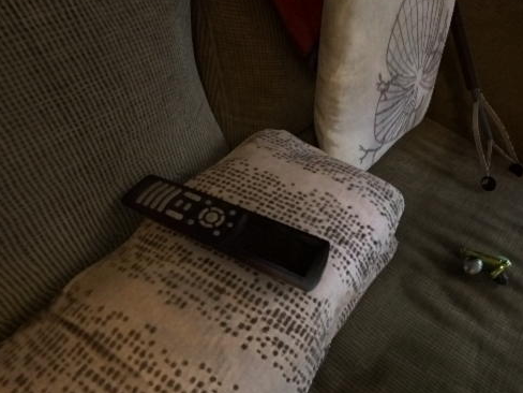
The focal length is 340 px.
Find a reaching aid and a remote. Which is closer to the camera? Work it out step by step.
Reaching aid: pixel (471, 81), depth ~ 71.9 cm
Remote: pixel (226, 223), depth ~ 35.4 cm
Compare the depths: 35.4 < 71.9
Closer to the camera: remote
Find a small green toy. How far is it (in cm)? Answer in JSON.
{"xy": [478, 257], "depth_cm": 59.0}
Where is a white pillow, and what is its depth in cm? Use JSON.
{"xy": [378, 33], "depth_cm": 49.3}
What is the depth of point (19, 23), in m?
0.27
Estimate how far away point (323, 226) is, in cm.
39.7
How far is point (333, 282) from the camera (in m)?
0.37
